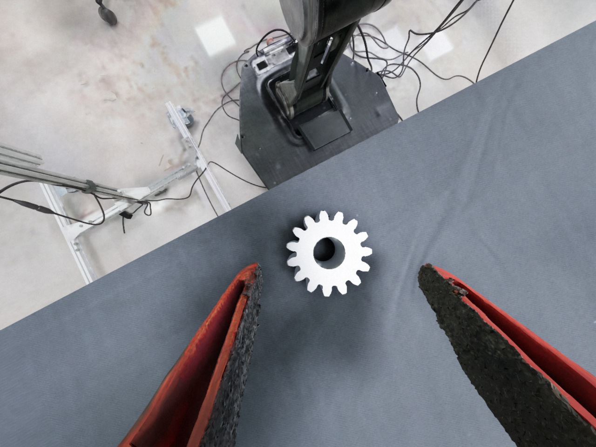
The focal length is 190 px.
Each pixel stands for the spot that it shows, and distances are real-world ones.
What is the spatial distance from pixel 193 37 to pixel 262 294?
1.569 metres

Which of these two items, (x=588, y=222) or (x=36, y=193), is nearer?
(x=588, y=222)

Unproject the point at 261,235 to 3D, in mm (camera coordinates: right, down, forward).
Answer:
(-22, 8, 118)

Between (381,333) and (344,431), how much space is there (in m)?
0.060

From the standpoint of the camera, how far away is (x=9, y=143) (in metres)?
1.050

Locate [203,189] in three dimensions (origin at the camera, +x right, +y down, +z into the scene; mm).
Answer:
(-513, -185, 1030)

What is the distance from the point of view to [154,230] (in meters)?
1.018

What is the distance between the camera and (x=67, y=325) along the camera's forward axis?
116 millimetres

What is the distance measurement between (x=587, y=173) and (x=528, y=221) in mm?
50

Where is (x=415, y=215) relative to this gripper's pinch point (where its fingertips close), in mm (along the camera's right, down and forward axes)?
(54, -29, 28)

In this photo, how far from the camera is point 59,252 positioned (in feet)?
3.328

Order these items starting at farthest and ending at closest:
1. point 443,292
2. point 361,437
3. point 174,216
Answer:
point 174,216 → point 361,437 → point 443,292

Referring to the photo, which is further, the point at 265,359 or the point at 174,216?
the point at 174,216

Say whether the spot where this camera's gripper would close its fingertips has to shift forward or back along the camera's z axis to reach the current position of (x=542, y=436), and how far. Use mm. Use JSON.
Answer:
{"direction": "back", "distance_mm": 47}

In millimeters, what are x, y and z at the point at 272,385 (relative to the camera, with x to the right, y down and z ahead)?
(-15, 97, 113)

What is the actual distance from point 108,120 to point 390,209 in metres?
1.554

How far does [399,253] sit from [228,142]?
112.6 cm

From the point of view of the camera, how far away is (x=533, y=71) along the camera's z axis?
12.4 cm

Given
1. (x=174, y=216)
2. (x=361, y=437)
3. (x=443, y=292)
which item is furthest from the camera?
(x=174, y=216)

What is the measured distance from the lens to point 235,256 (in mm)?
118

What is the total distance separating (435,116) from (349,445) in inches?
8.17

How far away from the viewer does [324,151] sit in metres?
0.714

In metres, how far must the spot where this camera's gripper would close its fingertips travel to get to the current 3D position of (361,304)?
0.040

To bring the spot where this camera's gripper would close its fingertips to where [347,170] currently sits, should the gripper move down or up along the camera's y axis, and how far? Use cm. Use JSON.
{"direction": "up", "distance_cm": 5.8}

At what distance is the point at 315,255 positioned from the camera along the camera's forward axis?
0.118 m

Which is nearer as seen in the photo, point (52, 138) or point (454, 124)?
point (454, 124)

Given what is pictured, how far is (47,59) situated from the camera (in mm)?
1077
